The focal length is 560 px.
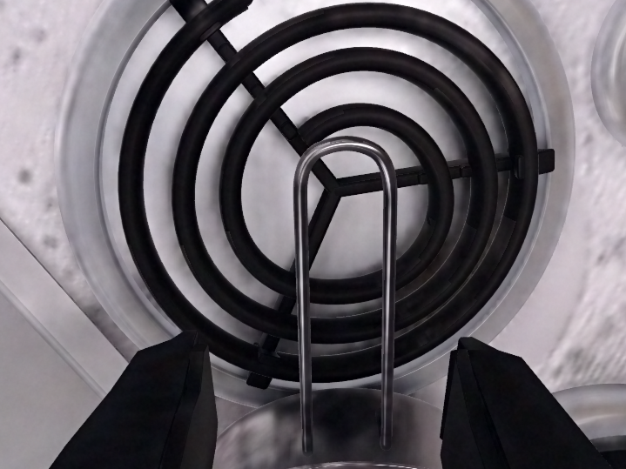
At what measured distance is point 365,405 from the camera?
0.136 meters

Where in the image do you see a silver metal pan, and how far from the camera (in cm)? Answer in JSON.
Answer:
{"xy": [291, 425], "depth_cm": 13.3}

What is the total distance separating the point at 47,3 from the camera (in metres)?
0.127

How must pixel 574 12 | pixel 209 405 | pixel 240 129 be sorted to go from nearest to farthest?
pixel 209 405 < pixel 240 129 < pixel 574 12

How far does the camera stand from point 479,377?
0.279ft

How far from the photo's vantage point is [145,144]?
125 mm

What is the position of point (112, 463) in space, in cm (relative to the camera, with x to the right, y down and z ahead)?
(-2.6, 2.9, 7.1)

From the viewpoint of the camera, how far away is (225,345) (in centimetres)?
14.0

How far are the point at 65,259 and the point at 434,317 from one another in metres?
0.100

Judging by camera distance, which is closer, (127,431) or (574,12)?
(127,431)

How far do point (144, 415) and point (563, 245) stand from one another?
5.28 inches

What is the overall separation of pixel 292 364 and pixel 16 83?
0.314 ft

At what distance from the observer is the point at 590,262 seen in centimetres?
17.0

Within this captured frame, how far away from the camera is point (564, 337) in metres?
0.177

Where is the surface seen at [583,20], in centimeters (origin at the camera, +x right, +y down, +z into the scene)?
(7.2, -5.7, 14.7)

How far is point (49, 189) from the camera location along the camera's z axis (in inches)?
5.49

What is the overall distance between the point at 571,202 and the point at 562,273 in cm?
2.2
